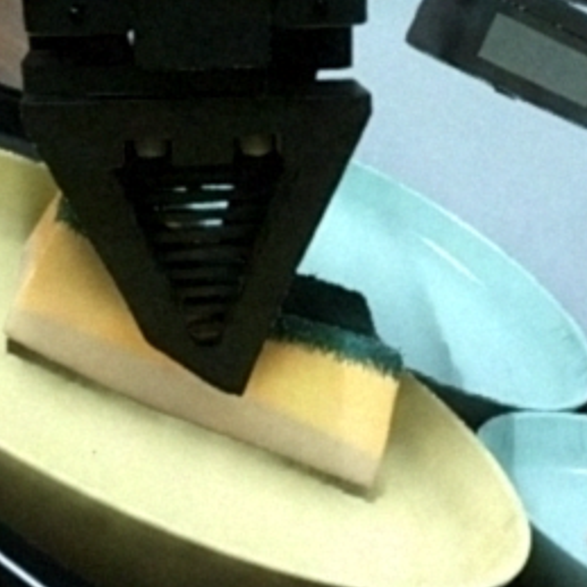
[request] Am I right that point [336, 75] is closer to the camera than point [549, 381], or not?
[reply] No.
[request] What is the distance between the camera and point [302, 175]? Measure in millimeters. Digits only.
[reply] 229
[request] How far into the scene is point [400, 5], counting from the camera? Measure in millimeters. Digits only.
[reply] 857
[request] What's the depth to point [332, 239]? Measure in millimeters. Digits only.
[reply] 462
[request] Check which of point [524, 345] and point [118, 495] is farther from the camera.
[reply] point [524, 345]
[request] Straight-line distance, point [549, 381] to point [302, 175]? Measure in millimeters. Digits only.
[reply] 240
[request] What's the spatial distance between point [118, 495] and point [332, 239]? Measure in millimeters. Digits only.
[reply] 263
